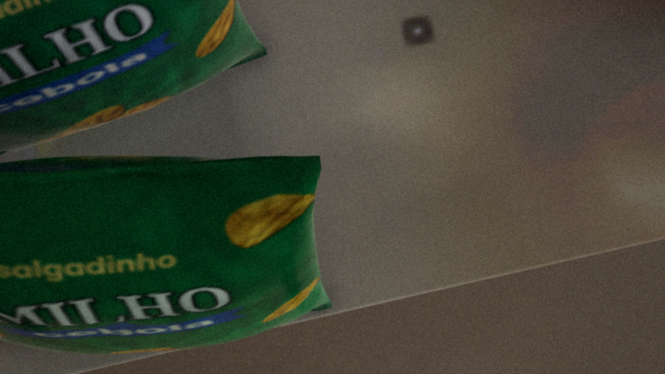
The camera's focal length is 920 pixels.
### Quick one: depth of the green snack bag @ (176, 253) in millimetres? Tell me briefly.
305 mm.

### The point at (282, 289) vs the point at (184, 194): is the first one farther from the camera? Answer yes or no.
Yes.

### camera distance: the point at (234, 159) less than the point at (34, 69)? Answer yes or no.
Yes.

